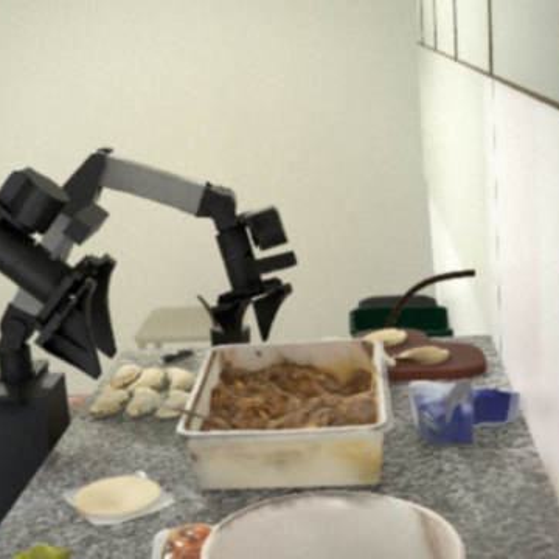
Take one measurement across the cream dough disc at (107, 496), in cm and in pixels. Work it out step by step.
True size: about 11.9 cm
Edge pixels: (74, 496), (159, 496)
Size in pixels = 159 - 74 = 85 px
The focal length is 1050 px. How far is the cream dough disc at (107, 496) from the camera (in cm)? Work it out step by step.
Distance from the camera = focal length * true size / size in pixels = 1050 * 11.9 / 85 = 147.0 cm
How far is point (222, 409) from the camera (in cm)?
162.2
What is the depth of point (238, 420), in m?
1.598
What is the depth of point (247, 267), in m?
1.780
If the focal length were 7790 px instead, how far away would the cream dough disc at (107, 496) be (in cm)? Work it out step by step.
Distance from the camera = focal length * true size / size in pixels = 7790 * 11.9 / 85 = 1090.6 cm
